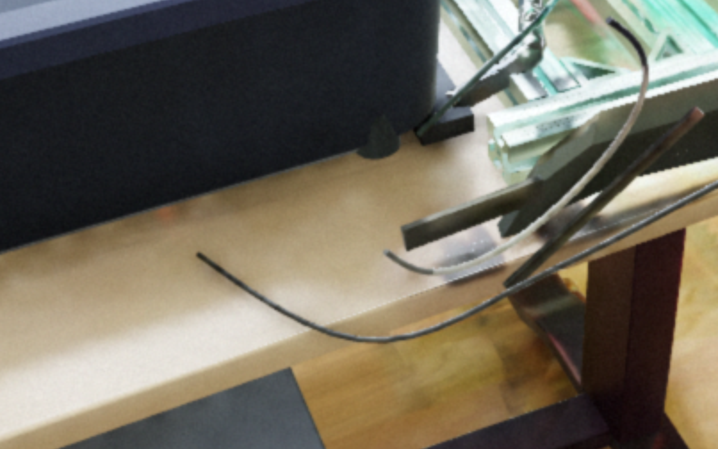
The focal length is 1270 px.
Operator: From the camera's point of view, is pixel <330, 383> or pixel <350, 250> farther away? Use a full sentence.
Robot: Between pixel <350, 250> and pixel <330, 383>, the more distant from the lens is pixel <330, 383>.
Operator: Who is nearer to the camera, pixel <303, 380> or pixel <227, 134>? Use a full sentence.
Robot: Of pixel <227, 134> and pixel <303, 380>, the one nearer the lens is pixel <227, 134>.
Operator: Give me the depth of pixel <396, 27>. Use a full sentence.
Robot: From the viewpoint of this photo, pixel <396, 27> is 79.0 centimetres away.
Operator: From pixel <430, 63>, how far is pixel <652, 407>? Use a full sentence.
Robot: Pixel <430, 63> and pixel <652, 407> sit about 71.4 centimetres from each other.
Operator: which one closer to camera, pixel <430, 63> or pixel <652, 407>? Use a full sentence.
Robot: Depth-wise, of pixel <430, 63> and pixel <652, 407>, the nearer is pixel <430, 63>.
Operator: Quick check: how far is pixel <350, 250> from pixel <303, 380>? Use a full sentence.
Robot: Going straight from pixel <350, 250> to pixel <303, 380> covers 97.2 centimetres.
